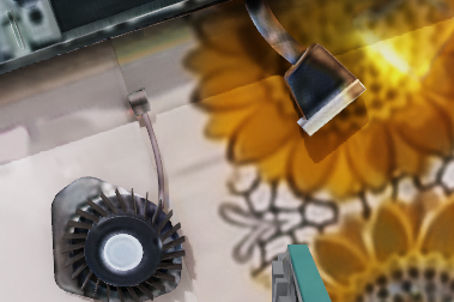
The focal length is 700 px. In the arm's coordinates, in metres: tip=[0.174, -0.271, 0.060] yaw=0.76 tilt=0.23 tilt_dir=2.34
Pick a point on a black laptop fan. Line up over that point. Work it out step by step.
Black laptop fan: pixel (90, 219)
Where the gripper would land: (108, 234)
Gap right in the picture ≈ -0.005 m
Gap up in the picture ≈ 0.003 m
Picture right, in the arm's axes = (cos(yaw), sin(yaw)) = (cos(0.76), sin(0.76)) = (0.725, 0.689)
Picture up, in the arm's axes = (-sin(yaw), cos(yaw)) = (-0.689, 0.725)
Move = gap right × picture right + gap up × picture up = -0.005 × (0.725, 0.689) + 0.003 × (-0.689, 0.725) = (-0.006, -0.001) m
Goal = tip + move = (0.174, -0.271) + (-0.006, -0.001) = (0.168, -0.272) m
Length of the move = √((-0.006)² + (-0.001)²) = 0.006 m
Lined up to begin with (within 0.02 m)? 0.006 < 0.02, so yes
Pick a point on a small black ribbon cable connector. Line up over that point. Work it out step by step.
Small black ribbon cable connector: pixel (304, 80)
Where the gripper would land: (108, 234)
Gap right in the picture ≈ 0.049 m
Gap up in the picture ≈ 0.039 m
Picture right, in the arm's axes = (cos(yaw), sin(yaw)) = (cos(0.76), sin(0.76)) = (0.725, 0.689)
Picture up, in the arm's axes = (-sin(yaw), cos(yaw)) = (-0.689, 0.725)
Move = gap right × picture right + gap up × picture up = 0.049 × (0.725, 0.689) + 0.039 × (-0.689, 0.725) = (0.009, 0.062) m
Goal = tip + move = (0.174, -0.271) + (0.009, 0.062) = (0.183, -0.209) m
Length of the move = √(0.009² + 0.062²) = 0.063 m
Lined up to begin with (within 0.02 m)? 0.063 ≥ 0.02, so no
